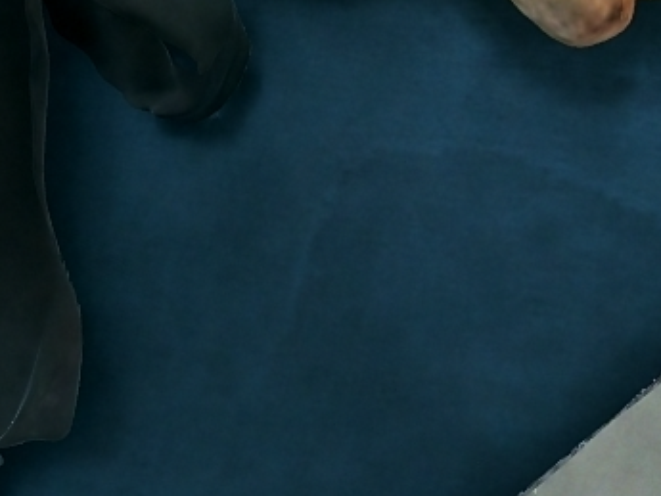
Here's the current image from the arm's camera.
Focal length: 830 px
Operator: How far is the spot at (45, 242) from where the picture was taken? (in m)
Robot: Looks like 0.228 m.
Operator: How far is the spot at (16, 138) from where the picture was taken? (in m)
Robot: It's roughly 0.248 m from the lens.
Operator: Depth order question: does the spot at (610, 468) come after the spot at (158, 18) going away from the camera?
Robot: no
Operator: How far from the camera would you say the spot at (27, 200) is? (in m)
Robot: The spot at (27, 200) sits about 0.236 m away.
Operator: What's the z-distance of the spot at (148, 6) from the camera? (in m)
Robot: 0.257 m.
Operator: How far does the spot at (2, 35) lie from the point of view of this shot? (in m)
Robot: Around 0.266 m.
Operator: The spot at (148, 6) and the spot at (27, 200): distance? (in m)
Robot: It's about 0.067 m.
